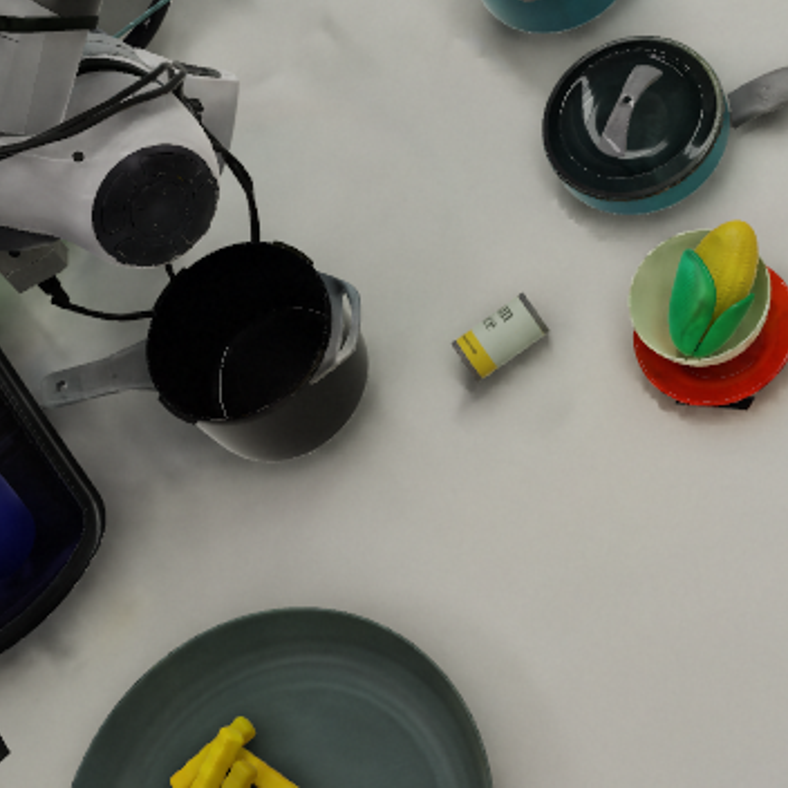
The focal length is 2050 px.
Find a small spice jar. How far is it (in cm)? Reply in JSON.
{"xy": [475, 352], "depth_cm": 119.2}
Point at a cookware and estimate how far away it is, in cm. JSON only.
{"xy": [657, 86], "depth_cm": 123.9}
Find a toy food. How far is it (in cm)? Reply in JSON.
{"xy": [692, 271], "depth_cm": 113.4}
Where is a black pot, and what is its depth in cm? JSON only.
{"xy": [274, 392], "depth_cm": 124.8}
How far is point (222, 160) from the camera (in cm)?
122.2
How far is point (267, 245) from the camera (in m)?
1.20
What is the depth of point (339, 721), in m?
1.14
